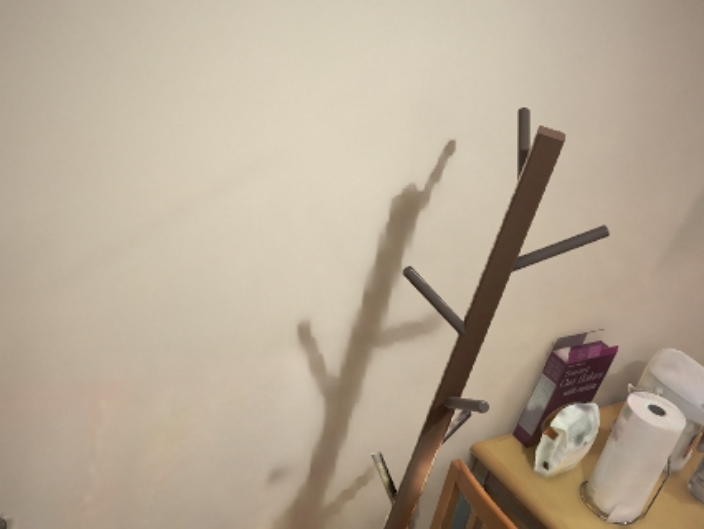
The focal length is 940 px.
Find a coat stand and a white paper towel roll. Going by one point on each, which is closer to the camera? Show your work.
Coat stand: at (470, 341), depth ≈ 161.6 cm
White paper towel roll: at (622, 488), depth ≈ 225.1 cm
Depths: 161.6 < 225.1
Answer: coat stand
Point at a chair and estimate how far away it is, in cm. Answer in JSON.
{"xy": [456, 483], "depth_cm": 218.8}
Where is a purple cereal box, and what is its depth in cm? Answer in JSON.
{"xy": [567, 361], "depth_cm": 234.2}
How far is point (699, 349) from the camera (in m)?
2.87
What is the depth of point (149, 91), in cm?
136.3
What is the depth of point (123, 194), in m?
1.43
